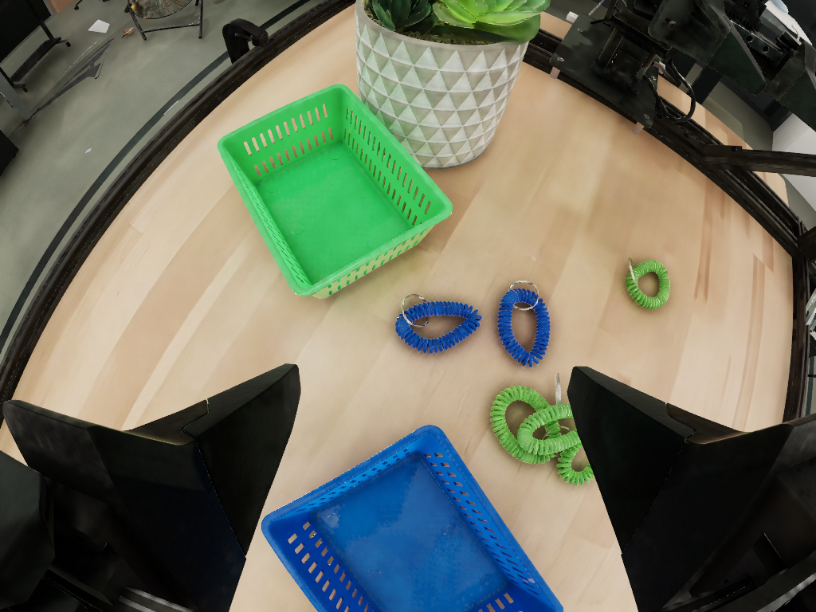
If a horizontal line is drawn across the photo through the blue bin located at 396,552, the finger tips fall above it.
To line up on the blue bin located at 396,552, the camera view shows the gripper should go down.
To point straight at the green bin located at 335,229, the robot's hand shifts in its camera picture up.
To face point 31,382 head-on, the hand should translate 14.6 in left and 3.4 in down.
